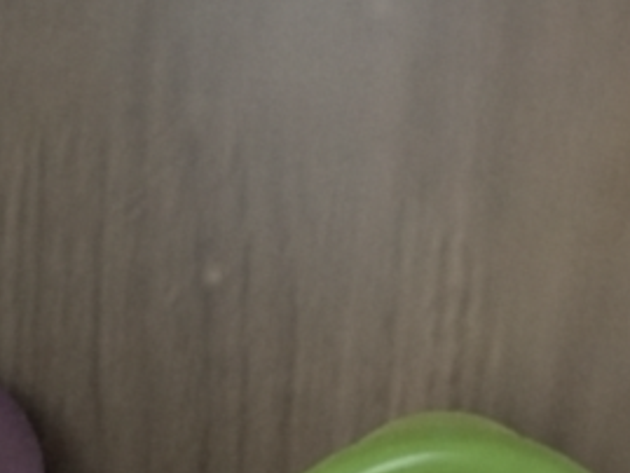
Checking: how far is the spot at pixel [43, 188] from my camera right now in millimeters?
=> It's roughly 173 millimetres from the lens.
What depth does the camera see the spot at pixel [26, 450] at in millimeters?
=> 169 millimetres or so.
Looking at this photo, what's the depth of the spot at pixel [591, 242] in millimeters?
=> The camera is 155 millimetres from the spot at pixel [591, 242].
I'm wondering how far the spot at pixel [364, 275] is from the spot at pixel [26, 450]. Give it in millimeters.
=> Around 72 millimetres, point to point.
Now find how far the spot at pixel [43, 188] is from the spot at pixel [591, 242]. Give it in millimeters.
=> Roughly 107 millimetres.
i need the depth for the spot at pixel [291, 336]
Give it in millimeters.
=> The camera is 166 millimetres from the spot at pixel [291, 336].
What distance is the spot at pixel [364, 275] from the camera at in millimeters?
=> It's about 163 millimetres away.
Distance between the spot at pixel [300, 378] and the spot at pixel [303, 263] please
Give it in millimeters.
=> About 23 millimetres, straight-line.
